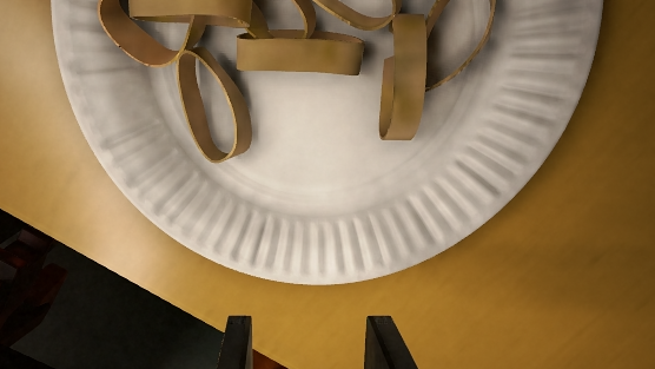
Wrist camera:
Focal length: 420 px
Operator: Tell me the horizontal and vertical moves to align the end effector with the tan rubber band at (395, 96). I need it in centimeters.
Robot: Shift 4.1 centimetres right and 7.3 centimetres up.
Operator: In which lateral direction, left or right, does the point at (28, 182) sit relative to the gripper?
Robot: From what I can see, left.
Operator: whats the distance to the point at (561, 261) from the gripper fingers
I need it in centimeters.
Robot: The fingertips are 18.1 centimetres from the point at (561, 261).
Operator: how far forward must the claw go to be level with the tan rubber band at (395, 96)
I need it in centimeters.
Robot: Still 7.4 centimetres.
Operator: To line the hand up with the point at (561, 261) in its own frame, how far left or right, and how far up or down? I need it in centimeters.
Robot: To line the gripper up with the point at (561, 261) in its own frame, it should move 14.7 centimetres right and 1.4 centimetres down.
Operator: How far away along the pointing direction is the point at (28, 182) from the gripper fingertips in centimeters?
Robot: About 10.1 centimetres.
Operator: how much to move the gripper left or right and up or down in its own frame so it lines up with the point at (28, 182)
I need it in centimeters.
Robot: The alignment correction needed for the point at (28, 182) in the gripper frame is 13.7 centimetres left and 3.1 centimetres up.
